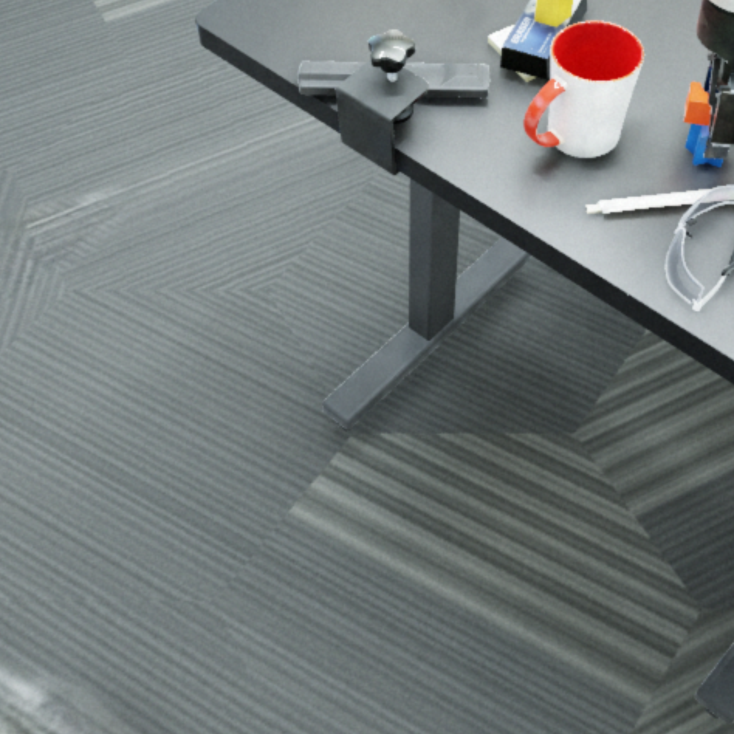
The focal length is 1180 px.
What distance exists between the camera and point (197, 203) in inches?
92.04

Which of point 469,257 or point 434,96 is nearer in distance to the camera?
point 434,96

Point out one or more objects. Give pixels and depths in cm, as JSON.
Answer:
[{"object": "clear safety glasses", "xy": [689, 288], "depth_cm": 108.4}, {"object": "black clamp mount", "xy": [366, 92], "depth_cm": 120.9}, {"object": "white mug", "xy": [609, 56], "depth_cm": 118.4}, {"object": "yellow block", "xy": [550, 0], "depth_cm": 124.5}]

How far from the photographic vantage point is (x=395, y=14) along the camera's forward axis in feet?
4.410

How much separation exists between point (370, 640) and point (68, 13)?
5.468 ft

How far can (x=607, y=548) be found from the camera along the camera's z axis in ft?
6.172

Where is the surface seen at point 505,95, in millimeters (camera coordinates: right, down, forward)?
(149, -292, 1265)

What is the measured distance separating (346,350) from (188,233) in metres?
0.425

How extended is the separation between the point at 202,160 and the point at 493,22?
3.866 ft

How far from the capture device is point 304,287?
2.207 metres

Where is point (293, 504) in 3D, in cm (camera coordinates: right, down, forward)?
(-12.1, 22.5, 194.1)

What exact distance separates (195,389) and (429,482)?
449 millimetres

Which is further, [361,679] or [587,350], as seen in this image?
[587,350]

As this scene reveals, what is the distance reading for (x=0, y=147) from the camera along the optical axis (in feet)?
8.015

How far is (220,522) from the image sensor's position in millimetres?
1924

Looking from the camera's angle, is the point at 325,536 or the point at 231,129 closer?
the point at 325,536

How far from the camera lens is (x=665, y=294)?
1107mm

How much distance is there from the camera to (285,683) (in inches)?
69.49
